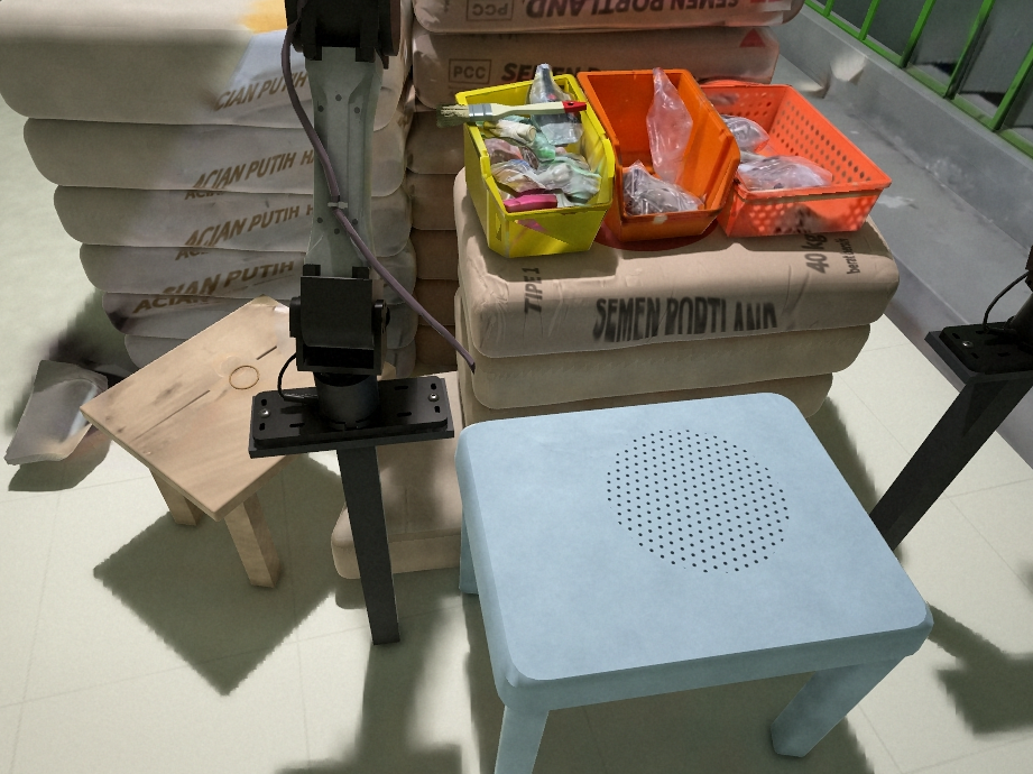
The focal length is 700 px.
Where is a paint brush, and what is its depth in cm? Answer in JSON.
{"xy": [448, 111], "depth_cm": 90.0}
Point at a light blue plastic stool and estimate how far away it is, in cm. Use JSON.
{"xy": [697, 581], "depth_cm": 74.7}
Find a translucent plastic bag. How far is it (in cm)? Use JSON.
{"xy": [670, 113], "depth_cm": 97.2}
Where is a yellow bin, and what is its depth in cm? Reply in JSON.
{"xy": [517, 232], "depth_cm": 87.8}
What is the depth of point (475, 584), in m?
1.133
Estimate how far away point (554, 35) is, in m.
1.059
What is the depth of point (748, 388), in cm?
110.1
